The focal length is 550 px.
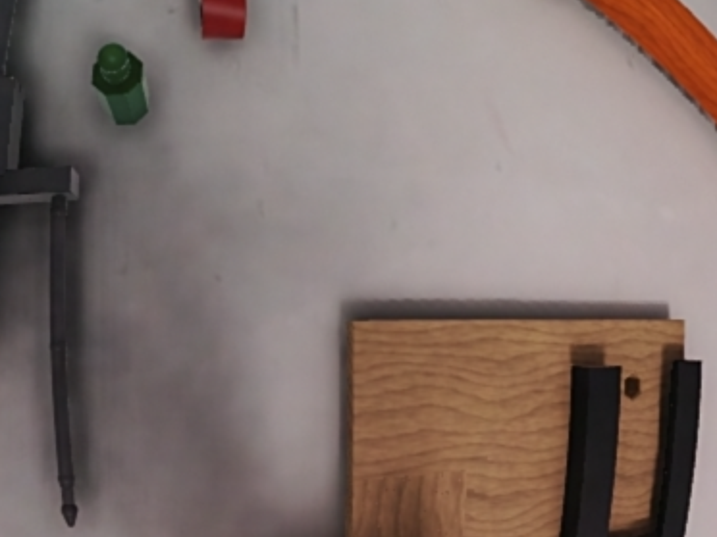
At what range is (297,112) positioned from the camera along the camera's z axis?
0.173 m

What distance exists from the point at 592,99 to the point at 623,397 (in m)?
0.119

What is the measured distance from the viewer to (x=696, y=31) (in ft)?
0.647

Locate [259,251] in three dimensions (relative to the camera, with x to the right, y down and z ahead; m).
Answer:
(-0.030, -0.005, 0.165)

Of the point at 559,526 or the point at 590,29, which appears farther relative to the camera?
the point at 590,29

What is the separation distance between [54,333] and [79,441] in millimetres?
36

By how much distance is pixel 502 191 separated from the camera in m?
0.192

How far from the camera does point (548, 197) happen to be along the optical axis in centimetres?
19.7

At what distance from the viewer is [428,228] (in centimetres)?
18.2

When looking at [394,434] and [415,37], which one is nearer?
[394,434]

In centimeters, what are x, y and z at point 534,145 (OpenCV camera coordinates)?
(6.7, -4.7, 19.8)

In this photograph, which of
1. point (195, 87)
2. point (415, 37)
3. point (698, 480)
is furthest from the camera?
point (698, 480)

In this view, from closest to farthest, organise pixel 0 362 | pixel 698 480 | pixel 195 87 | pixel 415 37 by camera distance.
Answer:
pixel 0 362 < pixel 195 87 < pixel 415 37 < pixel 698 480

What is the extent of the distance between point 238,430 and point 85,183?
0.292ft

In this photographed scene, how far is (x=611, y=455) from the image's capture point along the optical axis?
174mm

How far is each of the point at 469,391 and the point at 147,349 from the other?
10.0 centimetres

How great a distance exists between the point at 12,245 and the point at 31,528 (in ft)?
0.294

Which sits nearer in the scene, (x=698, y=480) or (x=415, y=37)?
(x=415, y=37)

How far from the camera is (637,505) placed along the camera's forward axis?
188 millimetres

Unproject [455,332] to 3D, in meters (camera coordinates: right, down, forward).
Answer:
(0.031, 0.019, 0.171)

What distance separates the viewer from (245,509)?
15.6cm

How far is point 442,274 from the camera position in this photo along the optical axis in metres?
0.182

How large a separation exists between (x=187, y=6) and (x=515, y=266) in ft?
0.469
